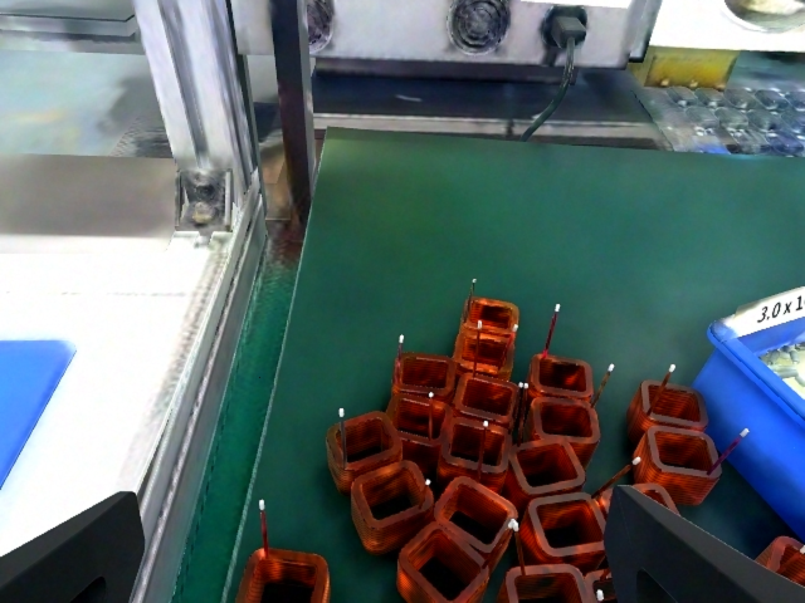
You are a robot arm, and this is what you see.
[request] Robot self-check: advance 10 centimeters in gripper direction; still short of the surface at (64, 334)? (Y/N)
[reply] Y
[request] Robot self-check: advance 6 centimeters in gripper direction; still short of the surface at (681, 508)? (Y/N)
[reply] Y
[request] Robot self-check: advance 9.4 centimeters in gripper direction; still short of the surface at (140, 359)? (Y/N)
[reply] Y
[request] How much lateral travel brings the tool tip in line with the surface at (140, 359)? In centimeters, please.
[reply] left by 12.7
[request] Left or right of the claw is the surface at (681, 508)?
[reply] right
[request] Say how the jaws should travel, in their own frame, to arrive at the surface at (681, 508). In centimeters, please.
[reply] right by 13.0 / down by 10.6 / forward by 11.6
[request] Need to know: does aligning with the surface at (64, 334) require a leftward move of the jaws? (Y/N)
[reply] Y
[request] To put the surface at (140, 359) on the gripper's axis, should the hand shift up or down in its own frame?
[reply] down
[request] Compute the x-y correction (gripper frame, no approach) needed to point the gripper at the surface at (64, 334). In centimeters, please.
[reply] left by 17.2 / down by 5.7
